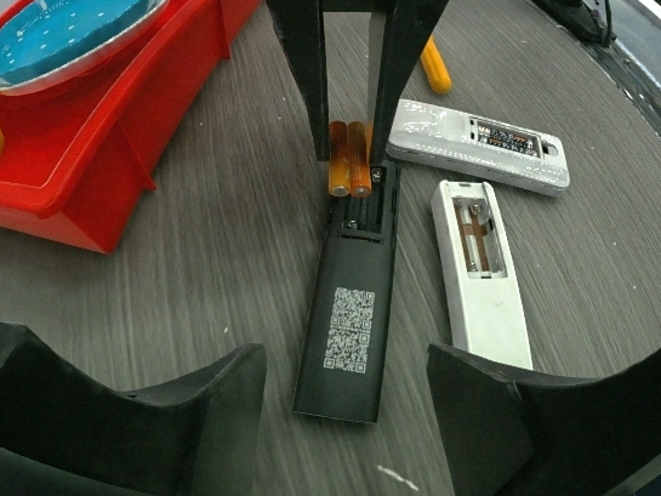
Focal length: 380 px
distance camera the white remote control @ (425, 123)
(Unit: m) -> about 0.230 m
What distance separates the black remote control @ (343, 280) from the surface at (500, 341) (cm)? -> about 8.3 cm
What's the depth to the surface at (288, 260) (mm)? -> about 207 mm
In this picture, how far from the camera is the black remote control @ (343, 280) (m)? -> about 0.186 m
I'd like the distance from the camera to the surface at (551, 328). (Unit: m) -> about 0.191 m
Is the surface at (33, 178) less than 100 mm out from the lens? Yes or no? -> no
